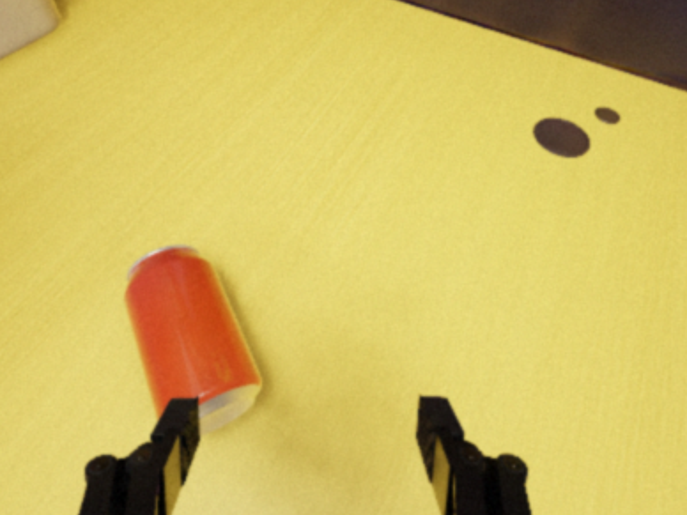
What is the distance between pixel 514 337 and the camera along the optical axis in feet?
1.15

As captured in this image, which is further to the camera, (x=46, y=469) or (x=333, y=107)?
(x=333, y=107)

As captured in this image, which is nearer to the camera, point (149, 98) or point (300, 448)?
point (300, 448)

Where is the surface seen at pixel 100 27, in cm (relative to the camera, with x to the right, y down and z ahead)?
(-31.5, -29.9, 49.7)

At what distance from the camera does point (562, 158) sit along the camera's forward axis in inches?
17.29

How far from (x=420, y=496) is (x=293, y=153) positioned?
29.8 centimetres

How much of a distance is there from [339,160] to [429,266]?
0.450 ft

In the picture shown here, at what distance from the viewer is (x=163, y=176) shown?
0.40 meters

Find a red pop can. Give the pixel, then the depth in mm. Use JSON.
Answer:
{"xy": [177, 282], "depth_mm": 281}

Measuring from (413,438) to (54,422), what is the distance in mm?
242

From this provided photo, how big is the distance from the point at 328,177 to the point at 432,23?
0.30m

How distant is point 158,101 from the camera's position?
44.1 centimetres

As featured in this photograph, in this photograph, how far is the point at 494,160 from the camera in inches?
17.02

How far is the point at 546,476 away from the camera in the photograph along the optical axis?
1.012ft

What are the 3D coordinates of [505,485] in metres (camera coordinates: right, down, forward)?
(0.039, 0.054, 0.117)

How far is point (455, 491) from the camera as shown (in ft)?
0.38

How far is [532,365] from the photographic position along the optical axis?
13.41 inches
